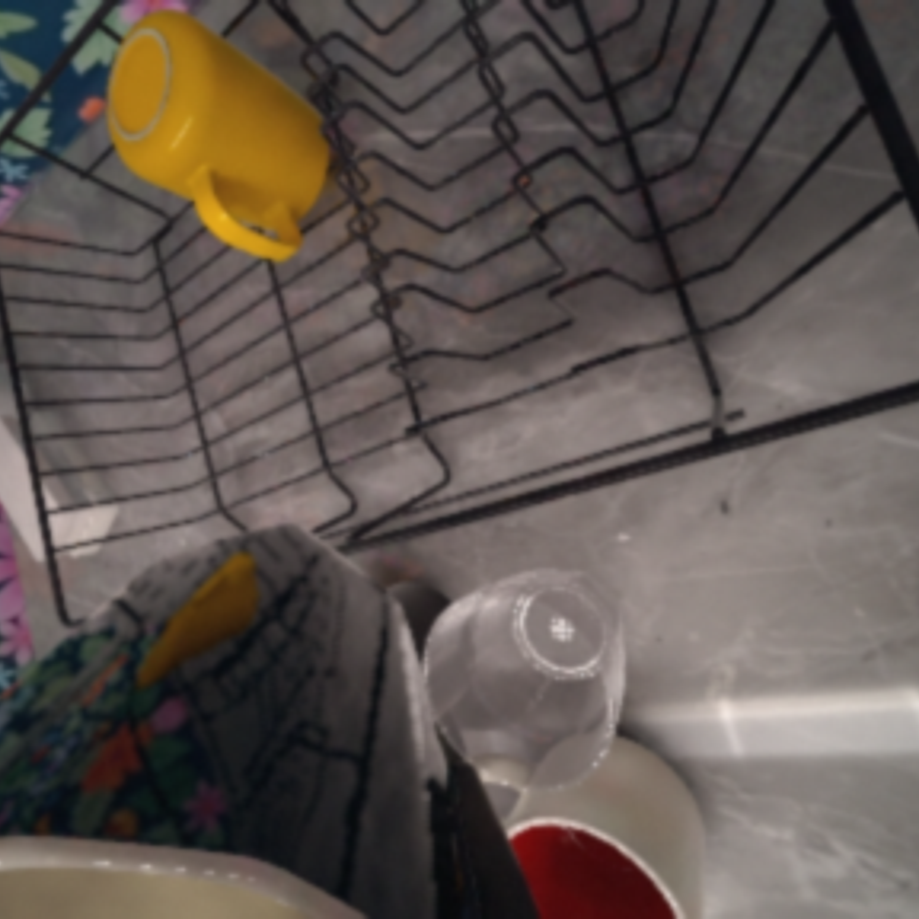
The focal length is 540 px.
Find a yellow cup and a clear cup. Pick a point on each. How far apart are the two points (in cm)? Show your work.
Yellow cup: pixel (173, 138), depth ≈ 26.4 cm
Clear cup: pixel (550, 719), depth ≈ 26.2 cm
Difference across the image ≈ 33.8 cm
Depth difference = 26.4 − 26.2 = 0.2 cm
Total distance = √(difference across the image² + depth difference²) = √(33.8² + 0.2²) = 33.8 cm
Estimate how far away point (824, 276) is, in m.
0.236
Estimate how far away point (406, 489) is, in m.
0.350
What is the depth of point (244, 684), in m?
0.070
